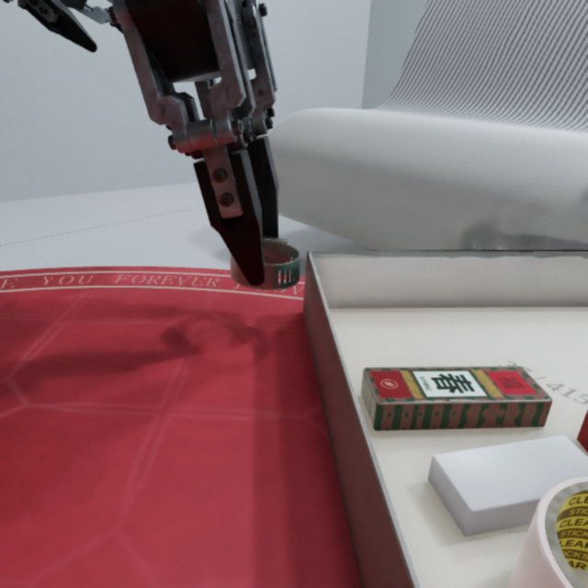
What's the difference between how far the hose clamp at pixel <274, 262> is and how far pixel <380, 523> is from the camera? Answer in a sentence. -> How much farther the hose clamp at pixel <274, 262> is than pixel <380, 523> from the camera: 14.5 centimeters.
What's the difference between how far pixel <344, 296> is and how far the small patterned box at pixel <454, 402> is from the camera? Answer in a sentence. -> How much farther pixel <344, 296> is than the small patterned box at pixel <454, 402> from the camera: 9.3 centimeters.
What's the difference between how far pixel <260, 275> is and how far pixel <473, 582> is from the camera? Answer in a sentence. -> How much farther pixel <260, 275> is than pixel <473, 582> from the camera: 9.4 centimeters.
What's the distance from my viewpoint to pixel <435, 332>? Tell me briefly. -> Pixel <435, 332> sits 25.1 centimeters from the camera.
